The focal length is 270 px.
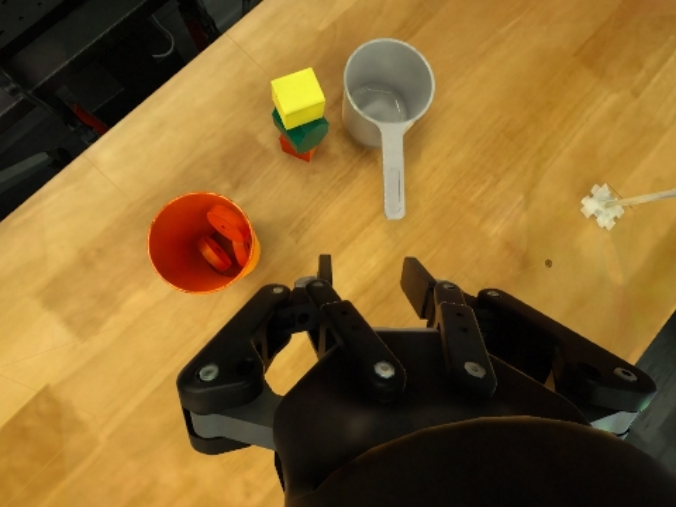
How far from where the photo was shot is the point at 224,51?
294mm

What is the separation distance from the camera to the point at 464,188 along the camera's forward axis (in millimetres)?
313

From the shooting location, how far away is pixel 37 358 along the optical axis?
0.250 meters

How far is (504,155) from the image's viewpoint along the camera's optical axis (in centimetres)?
32.2

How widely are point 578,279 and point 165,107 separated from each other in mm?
503

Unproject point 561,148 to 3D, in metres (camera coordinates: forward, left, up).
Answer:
(0.331, -0.269, 0.127)

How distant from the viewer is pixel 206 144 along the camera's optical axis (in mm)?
284

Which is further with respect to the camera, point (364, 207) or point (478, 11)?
point (478, 11)

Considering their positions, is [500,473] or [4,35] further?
[4,35]

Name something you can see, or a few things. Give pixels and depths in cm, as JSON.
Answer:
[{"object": "orange disc", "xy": [207, 244], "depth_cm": 23.7}, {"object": "white post", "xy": [607, 209], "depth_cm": 32.4}, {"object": "grey scoop", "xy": [375, 121], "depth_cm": 24.4}, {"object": "green octagonal block", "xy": [314, 135], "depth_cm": 24.5}, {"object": "yellow cube", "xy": [290, 99], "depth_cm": 20.1}]

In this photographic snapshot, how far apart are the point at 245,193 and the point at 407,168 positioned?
0.601 feet

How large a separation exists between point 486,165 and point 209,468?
440mm

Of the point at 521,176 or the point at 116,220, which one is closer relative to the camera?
the point at 116,220

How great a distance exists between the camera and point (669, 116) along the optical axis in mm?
352

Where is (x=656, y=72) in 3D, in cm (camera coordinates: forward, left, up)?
(35.5, -40.8, 23.3)

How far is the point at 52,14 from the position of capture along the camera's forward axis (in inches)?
11.46

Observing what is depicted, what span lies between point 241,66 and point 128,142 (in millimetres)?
146

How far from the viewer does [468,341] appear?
0.087 metres
